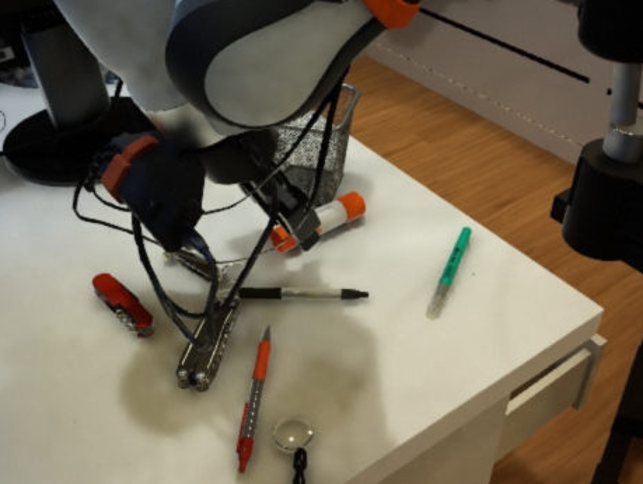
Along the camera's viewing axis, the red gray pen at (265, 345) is 61.0 cm out.
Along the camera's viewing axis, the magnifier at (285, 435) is 54.3 cm out.
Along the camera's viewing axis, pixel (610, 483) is 123.0 cm out.
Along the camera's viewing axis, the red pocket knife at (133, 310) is 63.7 cm out.
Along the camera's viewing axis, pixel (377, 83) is 253.9 cm out.
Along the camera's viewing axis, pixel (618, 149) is 22.2 cm out.
